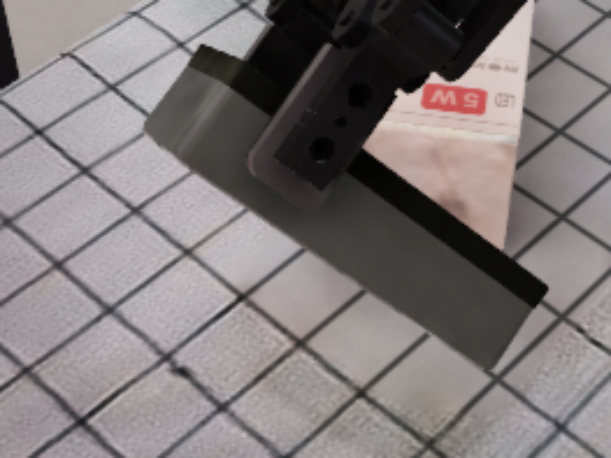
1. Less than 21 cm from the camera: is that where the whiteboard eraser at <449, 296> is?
no
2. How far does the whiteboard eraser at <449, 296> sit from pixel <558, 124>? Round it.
They're about 36 cm apart.
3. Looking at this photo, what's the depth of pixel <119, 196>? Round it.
The camera is 68 cm from pixel <119, 196>.
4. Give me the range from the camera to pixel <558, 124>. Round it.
About 71 cm from the camera.
